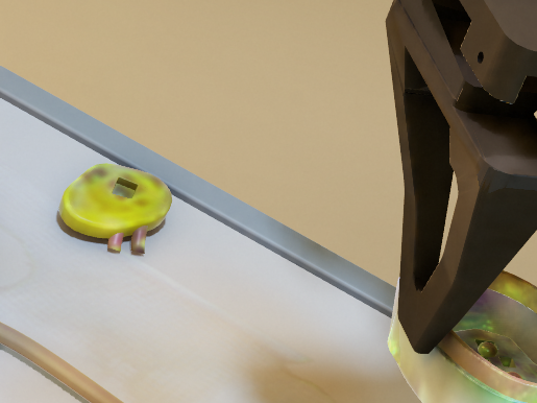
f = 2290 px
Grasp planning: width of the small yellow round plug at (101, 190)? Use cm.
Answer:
2.8 cm
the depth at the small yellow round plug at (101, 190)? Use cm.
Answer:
67.3 cm
